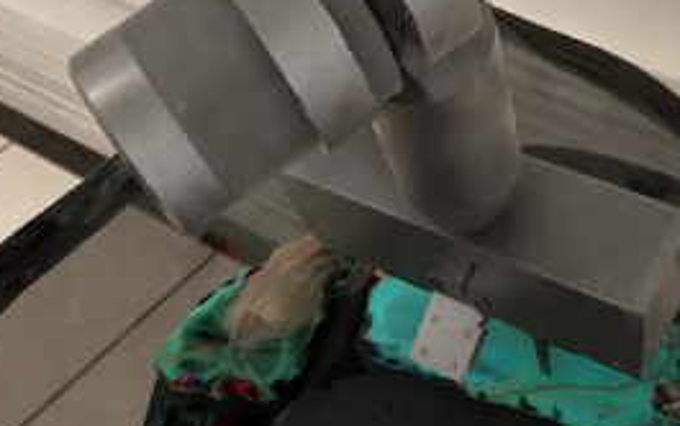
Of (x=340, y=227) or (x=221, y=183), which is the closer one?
(x=221, y=183)

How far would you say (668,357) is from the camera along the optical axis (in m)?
0.599

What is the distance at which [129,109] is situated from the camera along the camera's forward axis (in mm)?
275

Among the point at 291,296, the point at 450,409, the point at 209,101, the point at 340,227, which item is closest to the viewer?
the point at 209,101

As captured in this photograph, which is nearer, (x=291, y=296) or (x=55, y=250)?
(x=55, y=250)

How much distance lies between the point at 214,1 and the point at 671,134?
360 millimetres

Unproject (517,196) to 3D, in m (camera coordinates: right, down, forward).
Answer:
(0.068, -0.006, 0.425)

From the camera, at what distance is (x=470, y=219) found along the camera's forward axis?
41.5 cm

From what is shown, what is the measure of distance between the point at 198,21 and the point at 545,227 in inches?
7.35

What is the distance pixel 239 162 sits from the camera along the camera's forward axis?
28.6 centimetres

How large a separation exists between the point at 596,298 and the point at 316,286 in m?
0.291

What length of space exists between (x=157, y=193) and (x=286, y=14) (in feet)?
0.184

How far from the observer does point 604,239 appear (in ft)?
1.341

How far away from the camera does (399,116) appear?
13.37 inches

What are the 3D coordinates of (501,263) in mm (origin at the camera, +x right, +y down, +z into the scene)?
(62, 19, 418)

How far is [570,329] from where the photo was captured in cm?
44.9

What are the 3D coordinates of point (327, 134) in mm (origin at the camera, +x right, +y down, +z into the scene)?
(-4, -21, 291)

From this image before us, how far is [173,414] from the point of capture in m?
0.658

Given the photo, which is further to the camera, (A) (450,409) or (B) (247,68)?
(A) (450,409)

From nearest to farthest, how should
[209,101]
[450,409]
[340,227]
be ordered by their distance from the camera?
[209,101] → [340,227] → [450,409]

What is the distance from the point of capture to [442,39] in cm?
29.6

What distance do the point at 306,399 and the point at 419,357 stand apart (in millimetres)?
145

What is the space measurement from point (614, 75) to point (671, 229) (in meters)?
0.163
